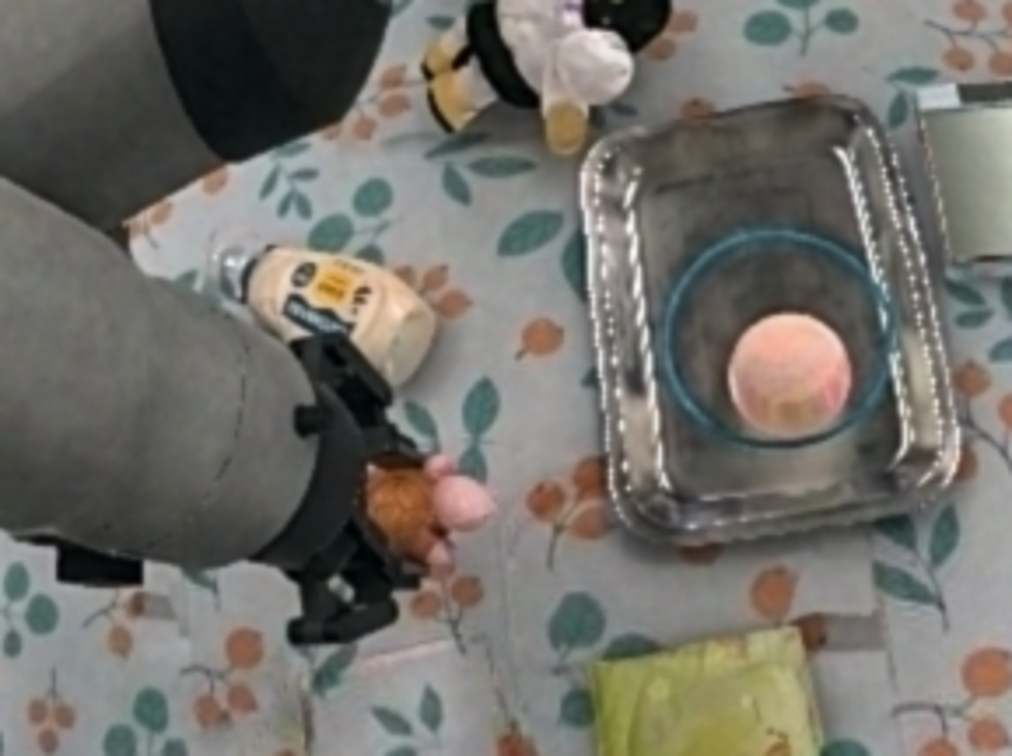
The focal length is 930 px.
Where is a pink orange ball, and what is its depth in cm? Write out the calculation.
Pixel: (793, 376)
Endpoints: (746, 419), (833, 332)
Apparent span = √((833 − 746)² + (419 − 332)²) = 123 px
True span ≈ 6.2 cm
Distance from the camera = focal length × true span / apparent span = 930 × 6.2 / 123 = 46.9 cm
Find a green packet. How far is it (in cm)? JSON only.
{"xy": [765, 750], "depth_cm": 42.7}
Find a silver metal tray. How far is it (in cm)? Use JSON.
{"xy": [632, 173], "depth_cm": 54.8}
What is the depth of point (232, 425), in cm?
25.9
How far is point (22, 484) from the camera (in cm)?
20.3
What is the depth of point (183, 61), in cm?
20.6
